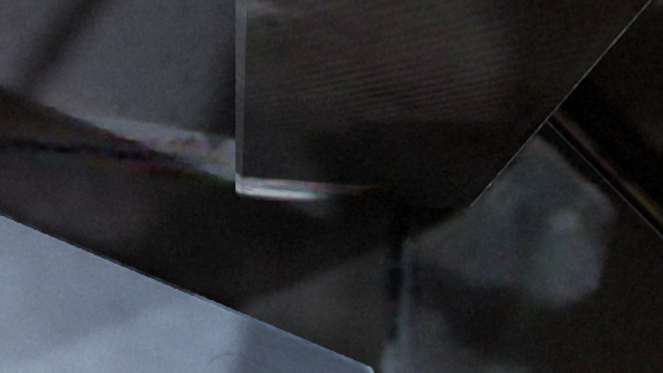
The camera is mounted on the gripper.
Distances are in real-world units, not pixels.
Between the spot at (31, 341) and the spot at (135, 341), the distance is 16 mm.
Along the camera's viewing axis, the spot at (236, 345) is 142 mm out.
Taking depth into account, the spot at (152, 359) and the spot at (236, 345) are 13 mm apart.
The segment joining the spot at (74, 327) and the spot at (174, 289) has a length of 16 mm.
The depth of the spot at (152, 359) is 140 mm.
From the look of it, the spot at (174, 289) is 143 mm from the camera.
